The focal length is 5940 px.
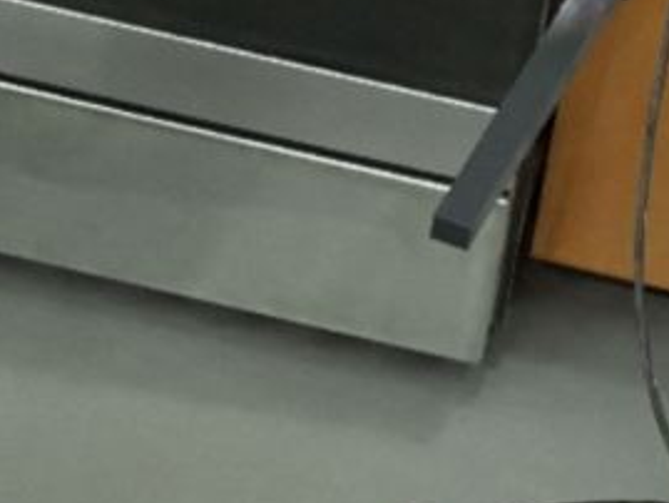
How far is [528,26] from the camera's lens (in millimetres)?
4313

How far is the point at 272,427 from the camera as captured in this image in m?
4.567

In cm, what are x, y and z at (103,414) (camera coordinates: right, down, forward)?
(-17.7, 12.5, 455.8)

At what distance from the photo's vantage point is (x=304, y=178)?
447.2 centimetres

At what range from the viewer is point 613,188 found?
4519mm

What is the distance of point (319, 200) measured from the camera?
448.5 cm

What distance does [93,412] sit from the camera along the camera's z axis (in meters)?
4.559

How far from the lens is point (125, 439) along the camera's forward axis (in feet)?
14.903

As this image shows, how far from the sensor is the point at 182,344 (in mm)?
4618

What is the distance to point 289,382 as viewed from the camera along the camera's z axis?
4602mm

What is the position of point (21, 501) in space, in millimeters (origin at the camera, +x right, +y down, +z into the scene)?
(-237, 189, 4487)
